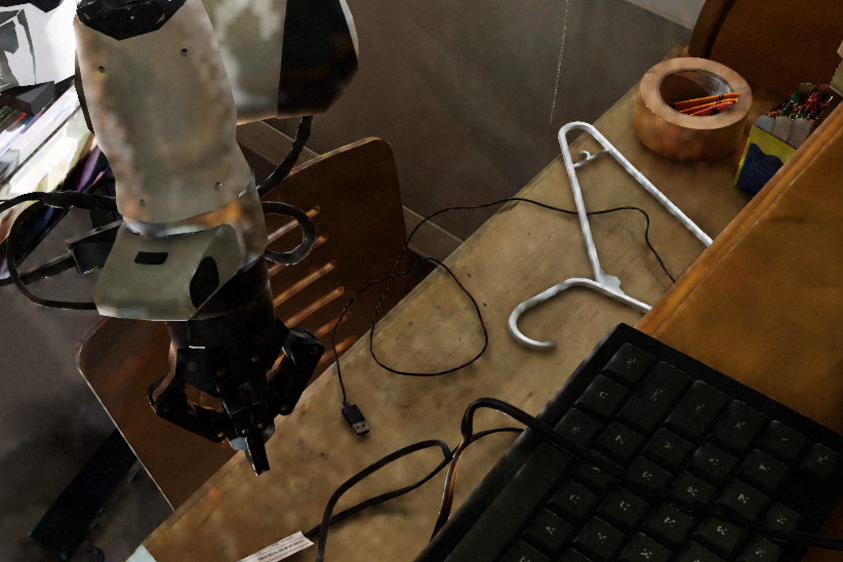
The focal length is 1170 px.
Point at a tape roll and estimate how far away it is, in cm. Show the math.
Location: (717, 143)
Edge pixels: (637, 96), (745, 123)
Size in the image = sqrt((745 - 637)**2 + (123 - 96)**2) = 111 px
Actual size ~ 11.5 cm
Depth = focal length * actual size / size in the image = 1170 * 11.5 / 111 = 121.2 cm
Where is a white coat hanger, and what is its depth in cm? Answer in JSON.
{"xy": [608, 288], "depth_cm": 114.6}
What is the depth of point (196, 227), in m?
0.705
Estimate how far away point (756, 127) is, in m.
1.171
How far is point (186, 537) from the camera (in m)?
1.008
